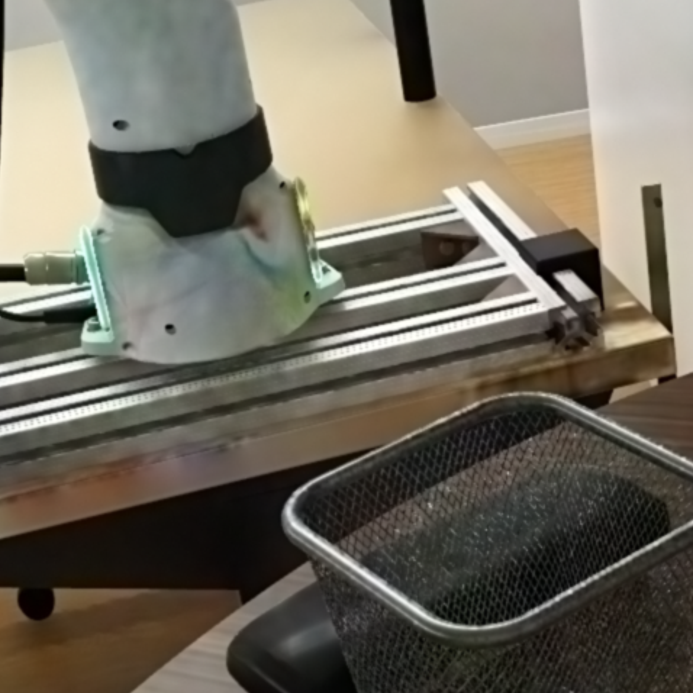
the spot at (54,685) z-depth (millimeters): 2289
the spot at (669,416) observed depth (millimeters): 722
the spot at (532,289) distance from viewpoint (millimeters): 1213
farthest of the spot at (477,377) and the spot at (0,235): spot at (0,235)
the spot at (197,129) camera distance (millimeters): 1108
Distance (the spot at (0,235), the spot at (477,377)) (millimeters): 586
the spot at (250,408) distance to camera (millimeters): 1162
